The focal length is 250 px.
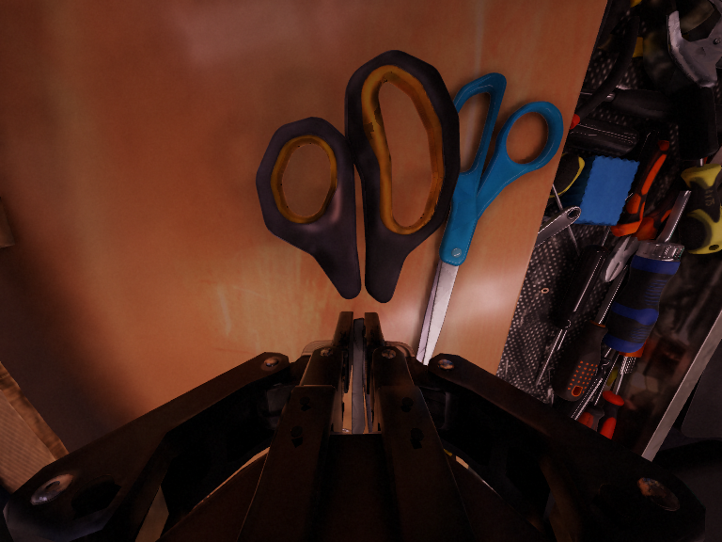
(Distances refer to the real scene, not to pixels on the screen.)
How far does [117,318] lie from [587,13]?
0.358m

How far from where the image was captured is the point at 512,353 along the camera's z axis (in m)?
0.335

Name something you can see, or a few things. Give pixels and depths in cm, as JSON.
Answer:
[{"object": "blue scissors", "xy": [464, 199], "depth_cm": 15.7}, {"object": "thick black screwdriver", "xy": [594, 134], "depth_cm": 23.9}, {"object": "black handled scissors", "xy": [423, 88], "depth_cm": 9.3}, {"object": "blue-handled screwdriver", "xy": [639, 310], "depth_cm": 27.6}, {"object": "orange dotted black screwdriver", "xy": [577, 353], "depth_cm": 31.0}]

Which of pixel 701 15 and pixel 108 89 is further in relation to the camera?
pixel 701 15

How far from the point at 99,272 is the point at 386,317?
209 millimetres

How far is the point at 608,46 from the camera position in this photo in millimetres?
238

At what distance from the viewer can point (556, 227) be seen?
0.869 ft

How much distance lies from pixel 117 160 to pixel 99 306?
108 mm

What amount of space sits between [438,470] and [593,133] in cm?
32.8

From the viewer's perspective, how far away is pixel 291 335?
0.634 feet

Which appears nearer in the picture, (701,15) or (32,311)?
(32,311)

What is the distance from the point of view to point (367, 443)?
2.32 inches

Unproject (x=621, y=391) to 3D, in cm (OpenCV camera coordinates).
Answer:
(35.0, 16.2, 33.8)

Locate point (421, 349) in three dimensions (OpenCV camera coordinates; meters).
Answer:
(0.045, 0.058, 0.187)

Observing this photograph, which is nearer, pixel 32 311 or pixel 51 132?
pixel 51 132

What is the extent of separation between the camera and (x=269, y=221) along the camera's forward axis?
10.9cm

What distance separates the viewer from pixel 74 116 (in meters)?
0.153

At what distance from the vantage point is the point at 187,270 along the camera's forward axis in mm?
179
